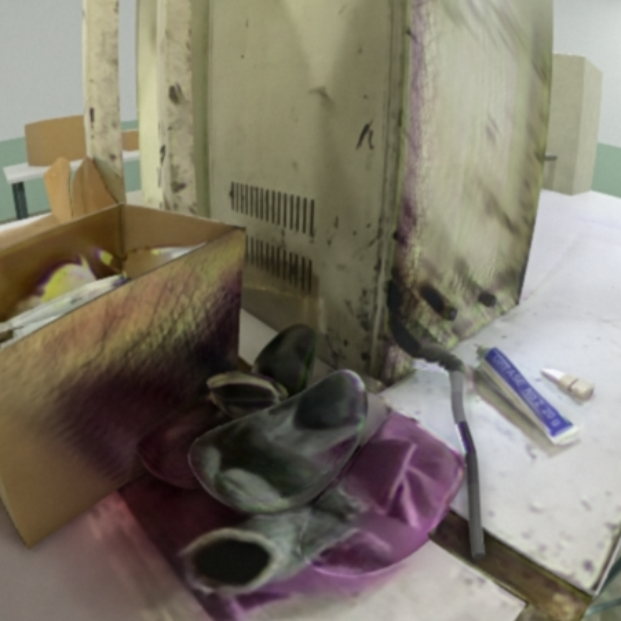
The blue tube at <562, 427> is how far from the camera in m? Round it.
0.29 meters
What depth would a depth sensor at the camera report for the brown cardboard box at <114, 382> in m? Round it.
0.23 meters
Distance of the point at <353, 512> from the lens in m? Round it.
0.23 meters
